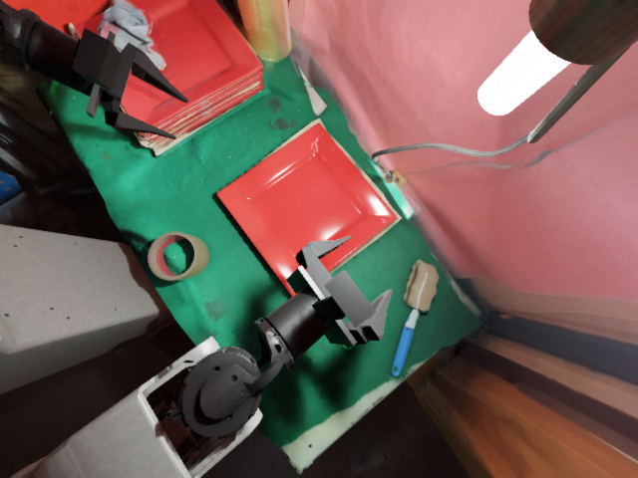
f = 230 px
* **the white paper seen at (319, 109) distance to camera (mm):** 514
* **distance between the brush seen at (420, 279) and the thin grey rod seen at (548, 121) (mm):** 360
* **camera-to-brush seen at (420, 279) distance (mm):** 447
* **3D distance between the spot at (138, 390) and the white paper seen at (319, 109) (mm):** 544
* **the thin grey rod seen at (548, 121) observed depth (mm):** 122
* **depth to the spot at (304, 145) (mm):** 480
